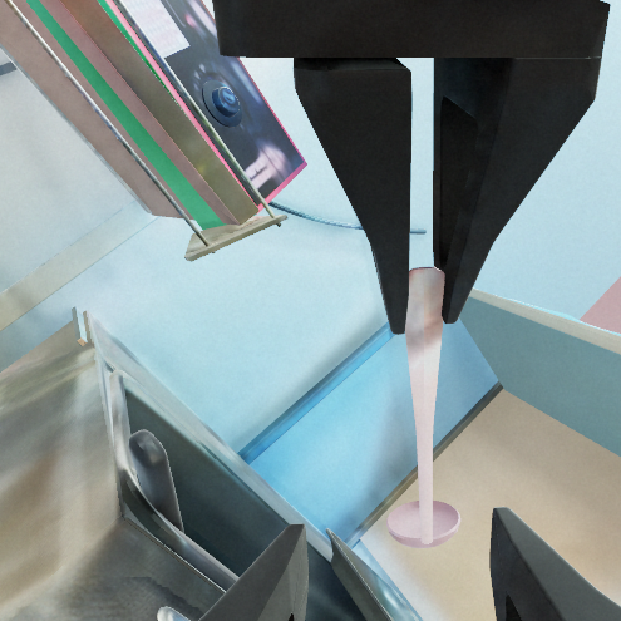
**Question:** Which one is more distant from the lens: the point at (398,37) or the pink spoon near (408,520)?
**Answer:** I think the pink spoon near (408,520).

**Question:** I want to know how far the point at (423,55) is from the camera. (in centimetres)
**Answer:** Estimated at 9.6 centimetres.

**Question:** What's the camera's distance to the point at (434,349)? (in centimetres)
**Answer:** I'd estimate 16.9 centimetres.

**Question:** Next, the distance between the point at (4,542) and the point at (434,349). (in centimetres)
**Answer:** Approximately 32.5 centimetres.

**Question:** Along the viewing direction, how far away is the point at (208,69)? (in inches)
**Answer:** Roughly 18.0 inches from the viewpoint.

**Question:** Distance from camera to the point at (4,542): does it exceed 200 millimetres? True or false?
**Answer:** true

